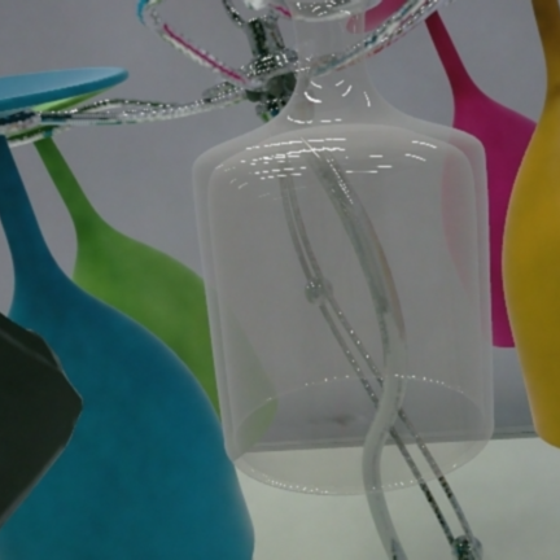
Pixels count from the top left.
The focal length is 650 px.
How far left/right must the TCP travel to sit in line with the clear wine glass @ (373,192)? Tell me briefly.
It's 0.3 centimetres right.
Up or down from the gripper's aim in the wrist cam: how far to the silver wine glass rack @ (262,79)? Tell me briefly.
Looks like 2.7 centimetres up.
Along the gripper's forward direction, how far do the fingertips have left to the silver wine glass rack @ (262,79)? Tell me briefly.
That'd be 13.7 centimetres.
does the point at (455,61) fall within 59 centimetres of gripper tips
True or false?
True
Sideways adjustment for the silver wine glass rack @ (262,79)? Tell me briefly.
It comes to 3.3 centimetres left.
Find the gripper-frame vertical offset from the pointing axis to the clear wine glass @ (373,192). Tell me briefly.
Move the gripper 1.4 centimetres up.
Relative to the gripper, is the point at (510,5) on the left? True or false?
False
